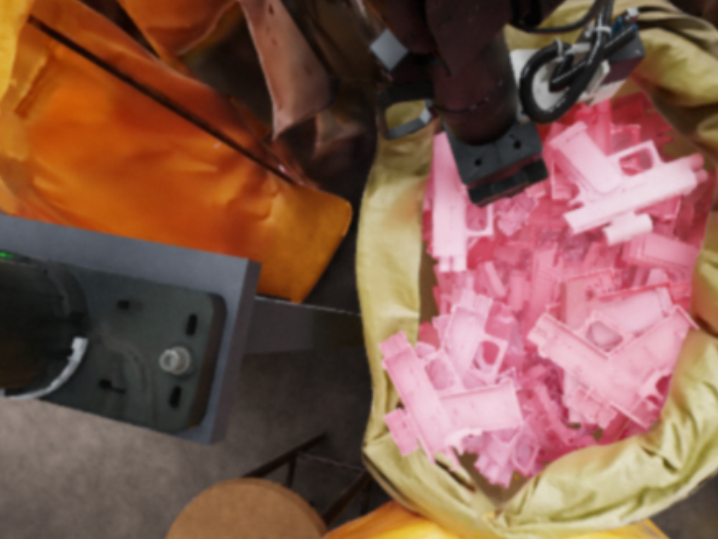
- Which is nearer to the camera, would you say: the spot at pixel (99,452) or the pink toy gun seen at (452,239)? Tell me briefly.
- The pink toy gun seen at (452,239), I think.
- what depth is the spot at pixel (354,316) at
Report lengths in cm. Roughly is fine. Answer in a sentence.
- The camera is 60 centimetres from the spot at pixel (354,316).
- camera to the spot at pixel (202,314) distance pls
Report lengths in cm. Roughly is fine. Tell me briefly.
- Around 20 centimetres.
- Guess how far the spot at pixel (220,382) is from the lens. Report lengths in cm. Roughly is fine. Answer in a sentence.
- Its depth is about 21 centimetres.
